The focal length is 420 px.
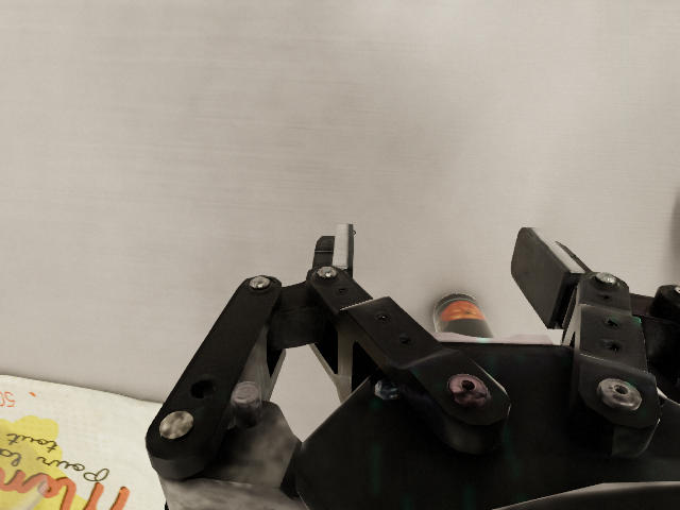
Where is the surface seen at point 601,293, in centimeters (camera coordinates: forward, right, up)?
(11.3, 7.1, -1.0)

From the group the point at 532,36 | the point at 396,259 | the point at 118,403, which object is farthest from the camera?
the point at 118,403

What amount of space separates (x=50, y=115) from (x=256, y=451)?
1.204ft

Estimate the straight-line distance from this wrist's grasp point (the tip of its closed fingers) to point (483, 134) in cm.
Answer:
17.3

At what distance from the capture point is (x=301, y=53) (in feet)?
0.988

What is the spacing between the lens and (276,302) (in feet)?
0.361

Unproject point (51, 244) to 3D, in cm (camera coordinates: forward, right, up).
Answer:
(37.4, -25.7, 0.9)

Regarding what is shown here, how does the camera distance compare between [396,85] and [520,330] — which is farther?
[520,330]

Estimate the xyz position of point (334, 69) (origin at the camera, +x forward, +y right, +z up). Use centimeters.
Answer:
(30.2, -0.4, 13.3)

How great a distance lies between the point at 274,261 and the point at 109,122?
0.556 ft

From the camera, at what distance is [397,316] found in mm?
95

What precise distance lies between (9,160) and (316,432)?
0.404m

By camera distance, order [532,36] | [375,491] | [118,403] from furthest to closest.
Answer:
[118,403], [532,36], [375,491]

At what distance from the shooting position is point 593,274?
0.122 m

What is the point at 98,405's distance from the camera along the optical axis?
42.0 centimetres

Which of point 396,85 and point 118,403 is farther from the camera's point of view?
point 118,403

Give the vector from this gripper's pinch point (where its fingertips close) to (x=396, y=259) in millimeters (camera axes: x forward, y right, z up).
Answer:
(175, 10, -10)

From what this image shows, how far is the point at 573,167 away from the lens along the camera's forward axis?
0.307 meters

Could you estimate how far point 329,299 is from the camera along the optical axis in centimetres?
10.9

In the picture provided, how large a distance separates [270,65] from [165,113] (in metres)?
0.091

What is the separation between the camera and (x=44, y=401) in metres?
0.431

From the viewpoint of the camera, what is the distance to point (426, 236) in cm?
33.6

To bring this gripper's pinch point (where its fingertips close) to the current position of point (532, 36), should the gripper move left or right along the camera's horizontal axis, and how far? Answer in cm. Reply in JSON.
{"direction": "right", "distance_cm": 9.3}

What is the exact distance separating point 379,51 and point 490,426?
0.936 ft

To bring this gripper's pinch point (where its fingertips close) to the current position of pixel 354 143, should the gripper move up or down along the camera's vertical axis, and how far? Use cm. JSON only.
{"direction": "up", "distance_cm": 7.8}

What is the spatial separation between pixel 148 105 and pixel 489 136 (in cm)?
25.9
